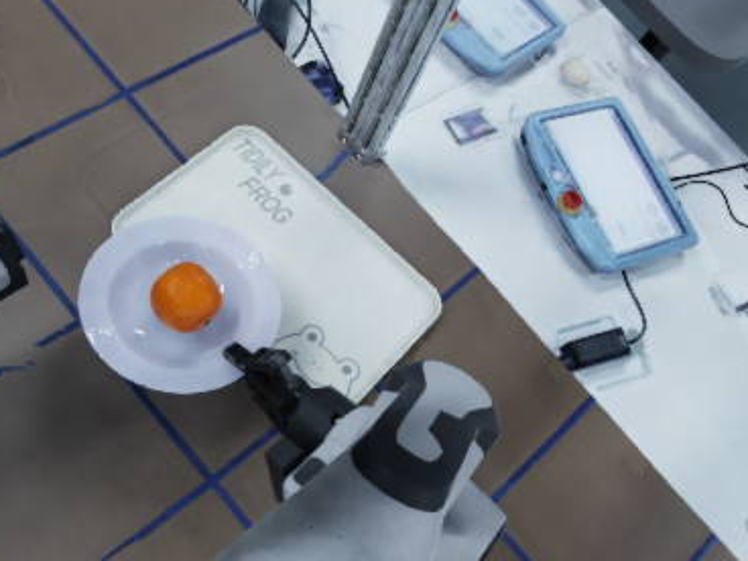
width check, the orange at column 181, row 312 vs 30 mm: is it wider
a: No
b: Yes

b

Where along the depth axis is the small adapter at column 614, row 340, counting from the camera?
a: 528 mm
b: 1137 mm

b

